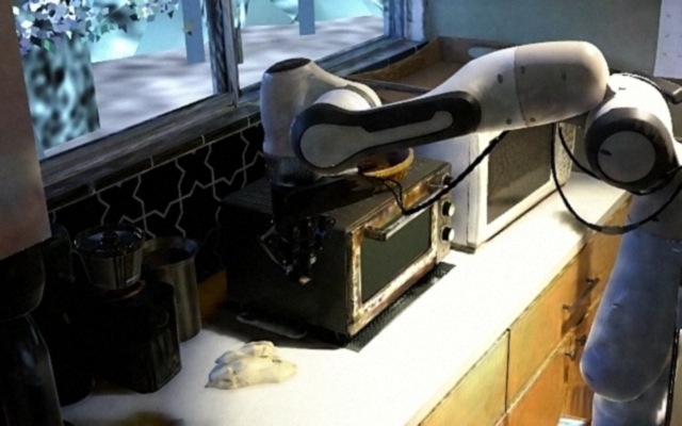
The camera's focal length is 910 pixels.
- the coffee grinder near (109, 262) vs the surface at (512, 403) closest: the coffee grinder near (109, 262)
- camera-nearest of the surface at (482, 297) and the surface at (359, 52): the surface at (482, 297)
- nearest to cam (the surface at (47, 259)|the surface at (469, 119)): the surface at (469, 119)
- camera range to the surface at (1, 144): 3.7 feet
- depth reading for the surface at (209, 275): 6.7 feet
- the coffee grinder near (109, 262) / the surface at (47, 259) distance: 0.4 feet
